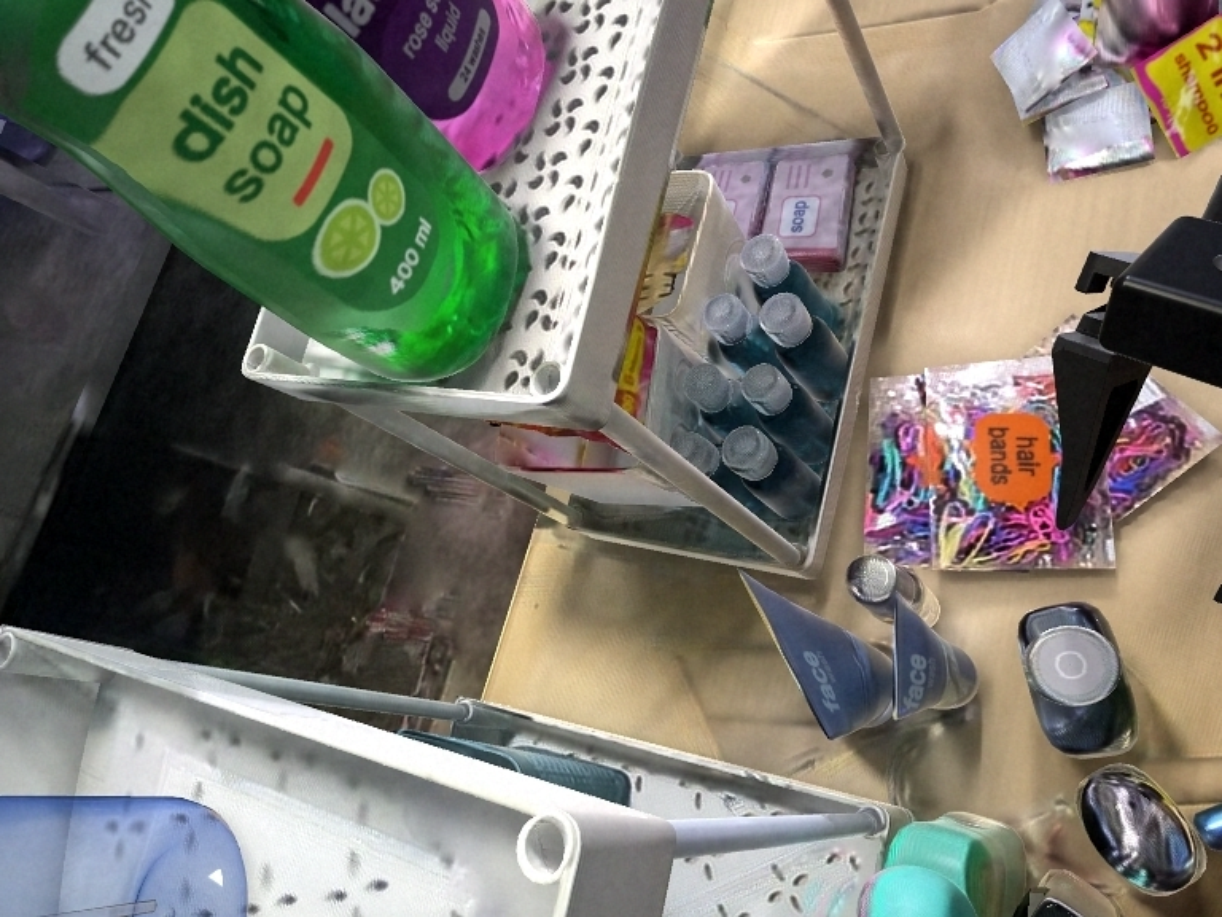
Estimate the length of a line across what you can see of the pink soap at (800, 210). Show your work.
True span ≈ 5.4 cm
Opposite edges: (768, 207), (852, 215)
Apparent span = √((852 − 768)² + (215 − 207)²) = 84 px
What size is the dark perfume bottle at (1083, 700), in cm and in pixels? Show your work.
True span ≈ 6.4 cm
Opposite edges: (1056, 605), (1099, 757)
Apparent span = √((1099 − 1056)² + (757 − 605)²) = 158 px
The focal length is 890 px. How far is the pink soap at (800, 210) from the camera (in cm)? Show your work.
Distance = focal length × true span ÷ apparent span = 890 × 5.4 ÷ 84 = 57.2 cm
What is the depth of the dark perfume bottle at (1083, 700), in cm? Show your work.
Distance = focal length × true span ÷ apparent span = 890 × 6.4 ÷ 158 = 36.1 cm
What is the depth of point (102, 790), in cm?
33.5
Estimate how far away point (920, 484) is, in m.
0.492
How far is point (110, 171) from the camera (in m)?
0.244
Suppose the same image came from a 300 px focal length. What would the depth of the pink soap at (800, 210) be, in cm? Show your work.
Distance = focal length × true span ÷ apparent span = 300 × 5.4 ÷ 84 = 19.3 cm
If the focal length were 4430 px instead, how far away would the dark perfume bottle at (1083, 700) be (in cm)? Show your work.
Distance = focal length × true span ÷ apparent span = 4430 × 6.4 ÷ 158 = 179.4 cm
